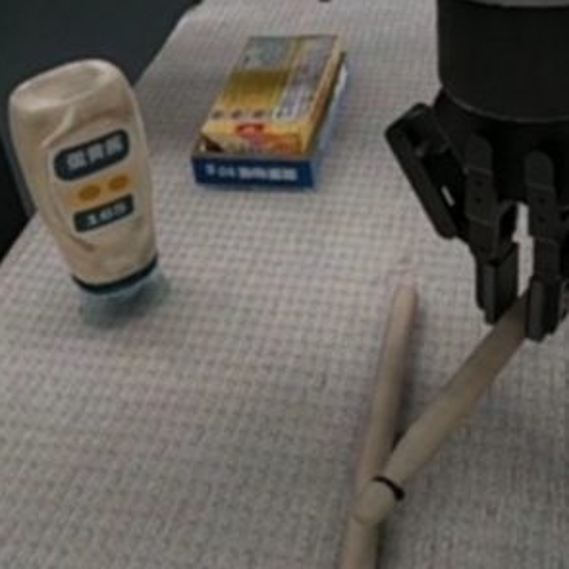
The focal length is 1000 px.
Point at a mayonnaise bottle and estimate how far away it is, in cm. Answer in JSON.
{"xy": [56, 134], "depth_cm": 50.3}
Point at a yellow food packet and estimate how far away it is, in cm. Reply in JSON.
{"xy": [251, 97], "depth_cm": 70.4}
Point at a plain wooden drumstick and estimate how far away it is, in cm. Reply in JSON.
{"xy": [379, 442], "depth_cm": 47.0}
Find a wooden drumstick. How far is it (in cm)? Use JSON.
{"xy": [421, 442], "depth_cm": 40.1}
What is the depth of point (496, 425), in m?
0.492
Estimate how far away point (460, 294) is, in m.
0.574
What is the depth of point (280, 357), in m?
0.548
